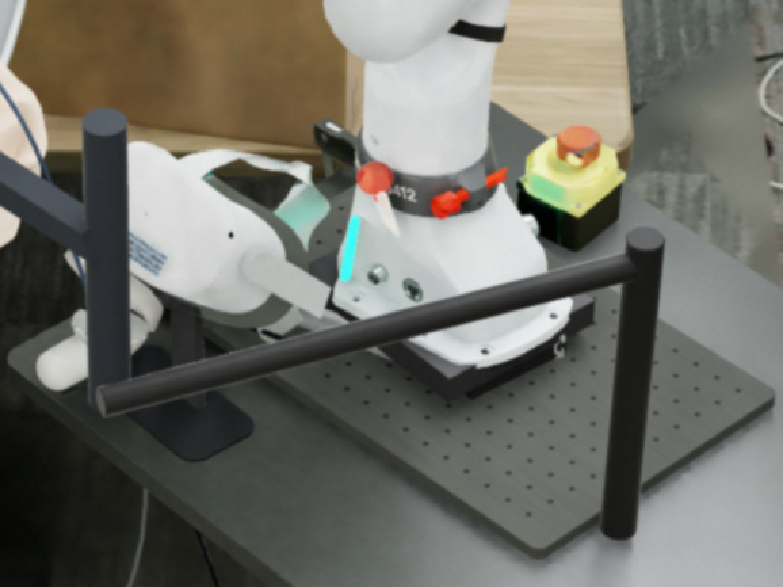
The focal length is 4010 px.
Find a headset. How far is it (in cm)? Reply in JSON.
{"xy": [170, 252], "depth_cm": 341.3}
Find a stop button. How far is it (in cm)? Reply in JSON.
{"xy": [553, 180], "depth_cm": 369.2}
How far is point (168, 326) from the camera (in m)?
3.653
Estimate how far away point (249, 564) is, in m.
3.432
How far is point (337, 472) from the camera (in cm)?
349.8
